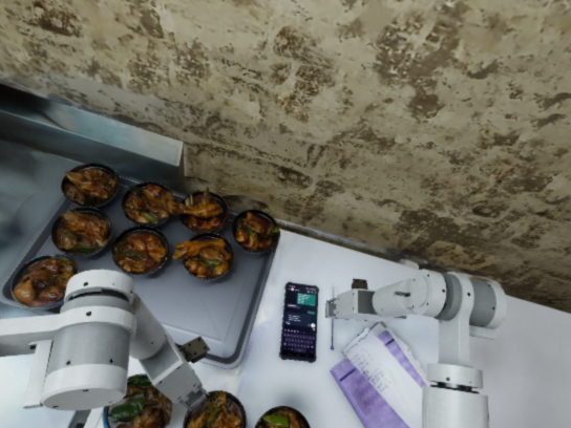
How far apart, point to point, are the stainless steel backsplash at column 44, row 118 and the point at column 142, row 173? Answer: Looks like 220 mm.
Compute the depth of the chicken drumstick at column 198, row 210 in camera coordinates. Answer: Around 842 mm.
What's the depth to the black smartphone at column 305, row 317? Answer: It's roughly 831 mm from the lens.
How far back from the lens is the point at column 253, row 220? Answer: Its depth is about 880 mm.
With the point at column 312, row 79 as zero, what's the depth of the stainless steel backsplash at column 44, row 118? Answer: Close to 195 mm.
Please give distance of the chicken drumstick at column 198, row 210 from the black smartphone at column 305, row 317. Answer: It comes to 328 mm.
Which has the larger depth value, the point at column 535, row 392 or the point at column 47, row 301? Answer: The point at column 535, row 392 is the farther one.
